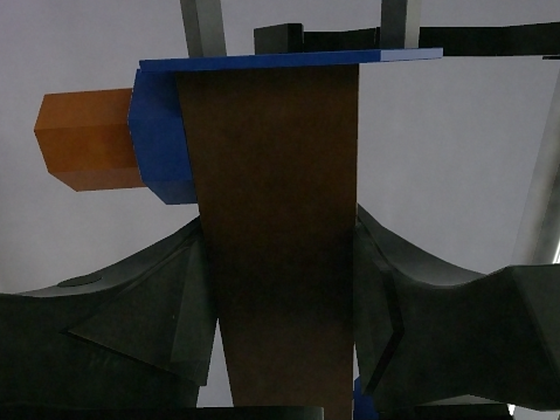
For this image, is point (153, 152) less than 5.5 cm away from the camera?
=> nope
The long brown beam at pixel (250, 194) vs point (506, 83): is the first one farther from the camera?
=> nope
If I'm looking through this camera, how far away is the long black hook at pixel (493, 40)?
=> roughly 12.2 cm
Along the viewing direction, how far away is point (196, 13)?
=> roughly 10.5 cm
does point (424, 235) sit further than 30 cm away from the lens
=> yep
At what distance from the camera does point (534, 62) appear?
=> roughly 40.7 cm
